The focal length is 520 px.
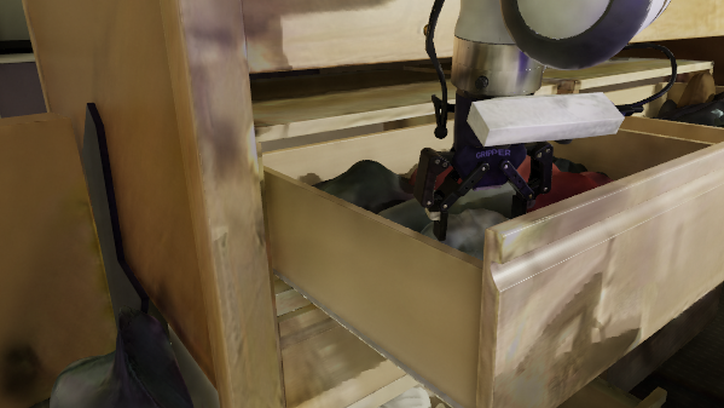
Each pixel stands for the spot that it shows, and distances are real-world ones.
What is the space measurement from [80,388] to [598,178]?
1056 mm

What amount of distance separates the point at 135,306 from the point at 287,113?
0.541 m

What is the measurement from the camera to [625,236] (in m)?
0.487

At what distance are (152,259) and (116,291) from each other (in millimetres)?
372

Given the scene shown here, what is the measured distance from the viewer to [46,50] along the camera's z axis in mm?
1449

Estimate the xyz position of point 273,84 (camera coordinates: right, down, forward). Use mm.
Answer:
(-180, -248, 1097)

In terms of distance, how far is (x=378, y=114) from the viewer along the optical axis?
2.484 ft

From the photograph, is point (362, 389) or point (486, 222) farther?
point (362, 389)

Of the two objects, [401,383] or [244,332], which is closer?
[244,332]

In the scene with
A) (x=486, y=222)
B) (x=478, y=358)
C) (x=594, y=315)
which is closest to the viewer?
(x=478, y=358)

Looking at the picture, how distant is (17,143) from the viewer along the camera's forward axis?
1.205 meters

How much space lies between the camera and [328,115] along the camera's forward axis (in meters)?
0.722

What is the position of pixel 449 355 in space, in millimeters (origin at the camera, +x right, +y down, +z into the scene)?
(78, 133, 461)

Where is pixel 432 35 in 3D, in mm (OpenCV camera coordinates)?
(51, -120, 371)

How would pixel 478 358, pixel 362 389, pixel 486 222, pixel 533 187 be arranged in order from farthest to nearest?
pixel 362 389 → pixel 486 222 → pixel 533 187 → pixel 478 358

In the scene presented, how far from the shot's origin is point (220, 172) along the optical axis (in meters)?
0.570

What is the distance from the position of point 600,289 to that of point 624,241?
2.06 inches

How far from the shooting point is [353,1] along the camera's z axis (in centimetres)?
61.7

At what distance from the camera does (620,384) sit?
1183mm

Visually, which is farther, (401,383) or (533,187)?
(401,383)

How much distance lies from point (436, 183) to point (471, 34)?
334 millimetres

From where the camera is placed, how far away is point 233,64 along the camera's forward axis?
1.802 ft

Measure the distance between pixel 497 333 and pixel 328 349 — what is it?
18.37 inches
